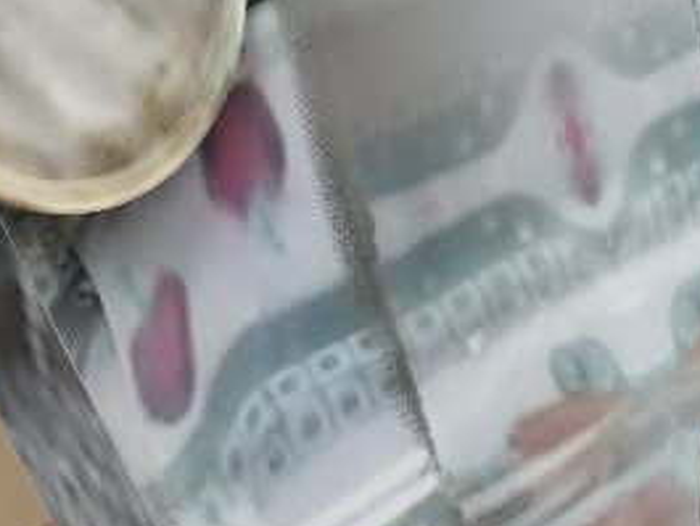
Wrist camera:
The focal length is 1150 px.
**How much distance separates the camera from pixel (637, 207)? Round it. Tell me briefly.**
Roughly 32 cm from the viewpoint.

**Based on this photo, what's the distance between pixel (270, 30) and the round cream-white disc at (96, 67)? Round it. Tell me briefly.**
About 4 cm apart.

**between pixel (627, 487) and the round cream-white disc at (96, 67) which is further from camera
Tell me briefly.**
The more distant is pixel (627, 487).

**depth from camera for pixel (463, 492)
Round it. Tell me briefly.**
Maybe 32 cm.

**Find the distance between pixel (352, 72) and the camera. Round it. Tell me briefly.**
It's about 28 cm away.

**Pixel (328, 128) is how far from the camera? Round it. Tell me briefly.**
It's roughly 28 cm from the lens.

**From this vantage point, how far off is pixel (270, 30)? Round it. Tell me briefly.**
26 cm from the camera.

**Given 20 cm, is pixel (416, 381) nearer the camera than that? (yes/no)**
no

